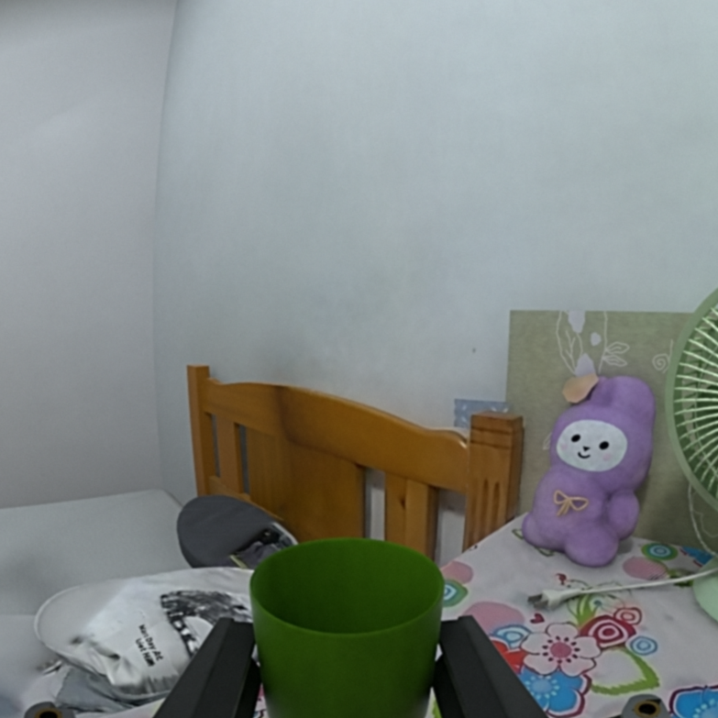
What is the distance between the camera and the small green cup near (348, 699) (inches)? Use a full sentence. Along the camera's viewing axis, the small green cup near (348, 699) is 3.7 inches out.
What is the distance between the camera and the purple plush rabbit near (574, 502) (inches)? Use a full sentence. Along the camera's viewing axis, the purple plush rabbit near (574, 502) is 19.3 inches out.
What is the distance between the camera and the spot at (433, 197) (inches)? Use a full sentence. Along the camera's viewing axis, the spot at (433, 197) is 29.5 inches out.
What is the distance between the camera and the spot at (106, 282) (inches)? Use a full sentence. Along the camera's viewing axis, the spot at (106, 282) is 64.7 inches out.
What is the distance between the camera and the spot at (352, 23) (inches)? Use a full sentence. Along the camera's viewing axis, the spot at (352, 23) is 33.3 inches out.
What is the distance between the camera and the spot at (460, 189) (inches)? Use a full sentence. Along the camera's viewing axis, the spot at (460, 189) is 27.8 inches out.
